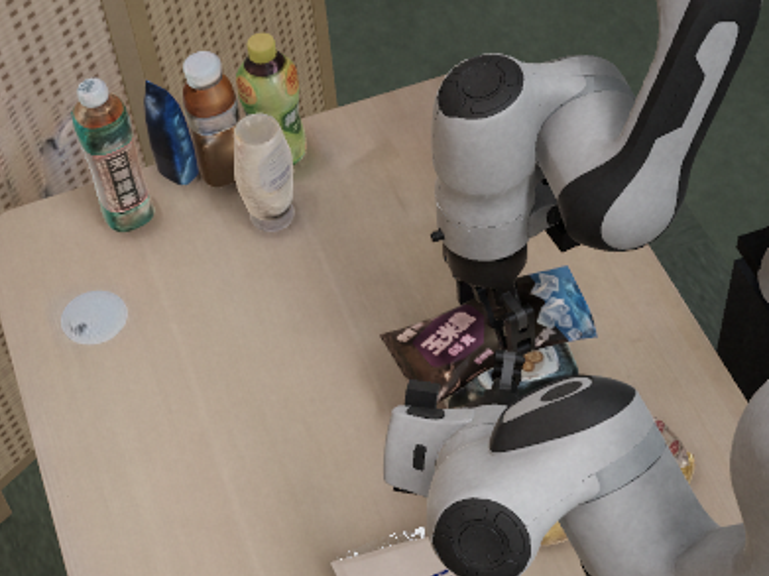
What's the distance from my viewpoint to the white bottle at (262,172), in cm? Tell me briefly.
Looks like 164 cm.
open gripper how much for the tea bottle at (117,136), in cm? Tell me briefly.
Best guess: 5 cm.
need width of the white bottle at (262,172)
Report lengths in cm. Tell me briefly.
roughly 7 cm
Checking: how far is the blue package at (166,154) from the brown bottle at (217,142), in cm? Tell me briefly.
That's roughly 7 cm.
